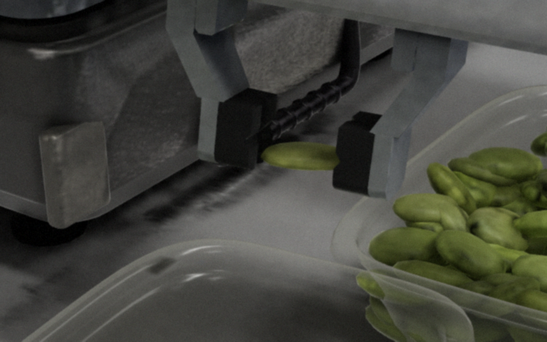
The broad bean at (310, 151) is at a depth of 360 mm.
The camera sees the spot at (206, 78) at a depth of 353 mm.
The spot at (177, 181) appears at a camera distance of 573 mm.
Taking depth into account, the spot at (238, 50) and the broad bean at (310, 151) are 173 mm apart.
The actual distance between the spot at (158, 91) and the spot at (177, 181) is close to 86 mm.
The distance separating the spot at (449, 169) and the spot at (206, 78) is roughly 150 mm.
